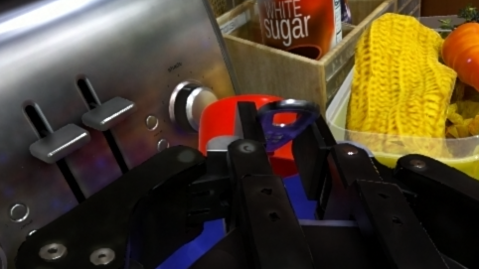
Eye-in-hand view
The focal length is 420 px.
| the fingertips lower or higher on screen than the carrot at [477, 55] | lower |
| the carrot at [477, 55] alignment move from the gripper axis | 17.1 centimetres to the right / 1.4 centimetres down |
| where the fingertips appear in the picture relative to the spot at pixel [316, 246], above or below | above |
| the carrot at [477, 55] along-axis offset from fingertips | 15.1 centimetres |
